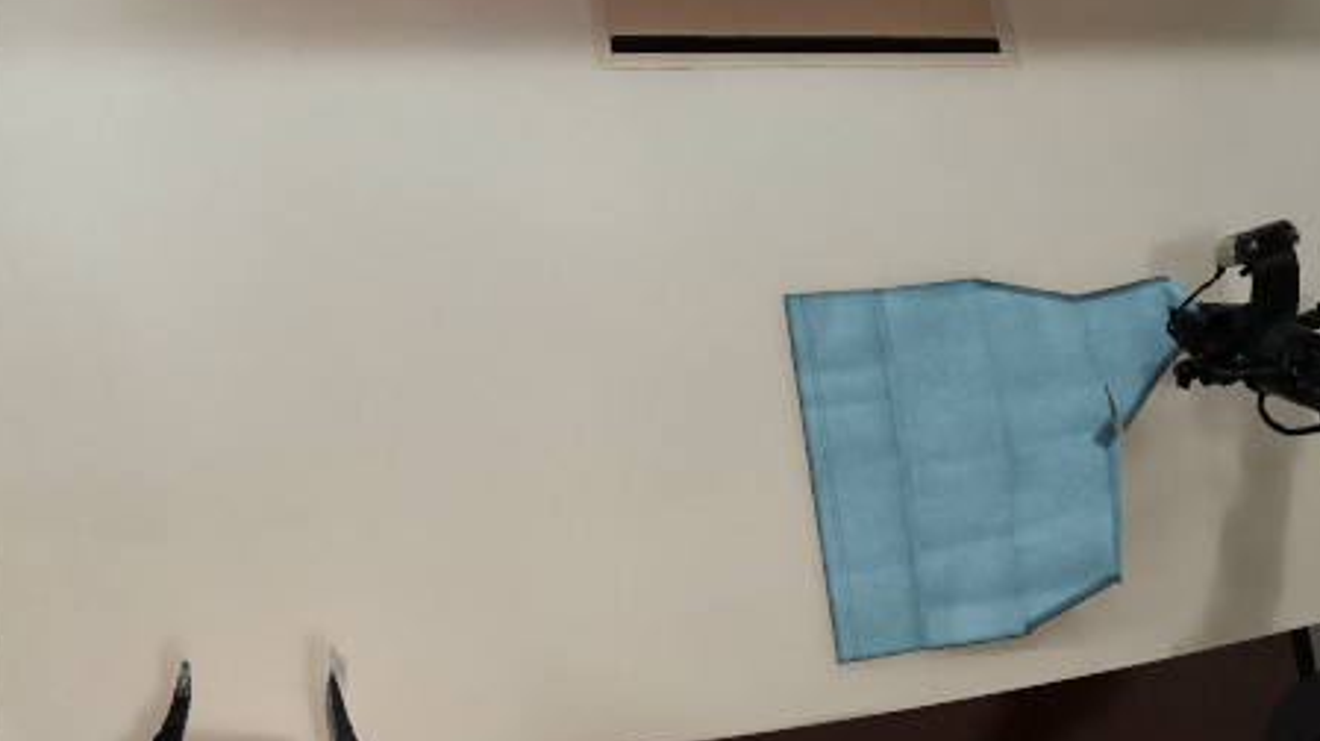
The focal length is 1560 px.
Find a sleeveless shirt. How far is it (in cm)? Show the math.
Location: (951, 469)
Edges: (982, 279), (1032, 629)
Size in the image = sqrt((1032 - 982)**2 + (629 - 279)**2) = 354 px
Physical size ~ 29.5 cm
Depth = focal length * physical size / size in the image = 1560 * 29.5 / 354 = 130.0 cm
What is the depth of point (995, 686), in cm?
119.6
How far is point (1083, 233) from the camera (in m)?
1.37
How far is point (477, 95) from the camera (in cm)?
125.0
